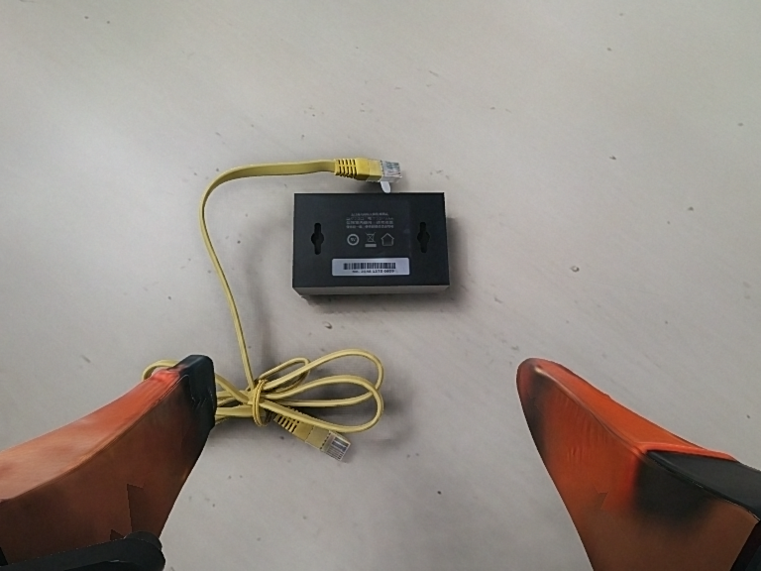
the black network box @ (412,253) width: 5.4 centimeters.
est. distance the black network box @ (412,253) to the yellow ethernet cable @ (389,171): 5.6 centimeters.
the black network box @ (412,253) span: 8.2 centimeters.
